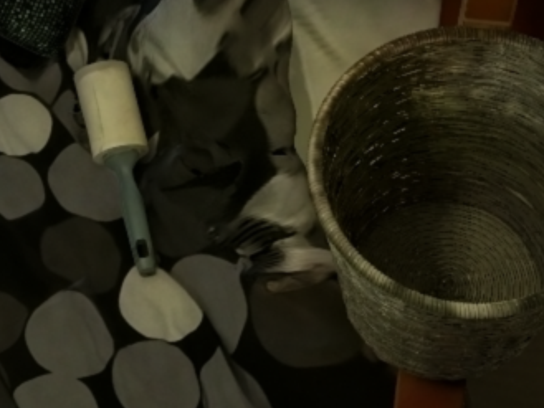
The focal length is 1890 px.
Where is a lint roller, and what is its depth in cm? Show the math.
Position in the image: (106, 141)
Endpoints: (98, 62), (150, 271)
Apparent size = √((150 - 98)² + (271 - 62)²) = 215 px
Real size ≈ 23.6 cm
Depth = focal length · real size / apparent size = 1890 · 23.6 / 215 = 207.5 cm
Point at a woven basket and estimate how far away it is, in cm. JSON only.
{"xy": [440, 319], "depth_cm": 156.9}
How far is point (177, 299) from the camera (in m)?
1.99
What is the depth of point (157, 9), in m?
2.10
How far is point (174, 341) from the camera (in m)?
1.98
